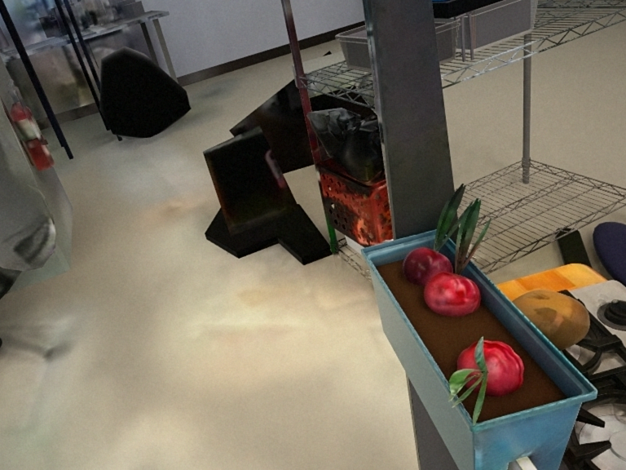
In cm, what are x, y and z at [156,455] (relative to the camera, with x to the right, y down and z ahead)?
(-40.6, 57.5, 129.3)

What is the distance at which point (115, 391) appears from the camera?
59.82 inches

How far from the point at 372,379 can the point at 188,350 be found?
608 mm

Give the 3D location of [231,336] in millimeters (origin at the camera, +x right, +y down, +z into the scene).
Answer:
(-266, 333, 1644)

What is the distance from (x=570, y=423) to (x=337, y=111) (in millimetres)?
1204

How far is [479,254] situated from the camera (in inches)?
70.47

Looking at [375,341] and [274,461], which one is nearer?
[274,461]

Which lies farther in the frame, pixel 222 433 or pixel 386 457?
pixel 222 433

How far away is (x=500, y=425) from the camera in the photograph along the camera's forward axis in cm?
38.9

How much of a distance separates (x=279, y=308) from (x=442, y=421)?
1.275 metres

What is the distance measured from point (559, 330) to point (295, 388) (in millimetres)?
964

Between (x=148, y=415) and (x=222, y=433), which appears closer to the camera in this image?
(x=222, y=433)

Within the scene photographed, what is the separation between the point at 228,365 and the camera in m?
1.531

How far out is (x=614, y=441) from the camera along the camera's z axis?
1.652 feet

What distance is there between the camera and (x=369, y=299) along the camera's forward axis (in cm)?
168.7

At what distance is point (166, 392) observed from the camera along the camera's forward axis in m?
1.481

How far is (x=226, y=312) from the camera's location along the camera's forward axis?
69.18 inches

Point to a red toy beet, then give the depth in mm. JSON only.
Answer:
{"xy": [466, 299], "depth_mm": 502}
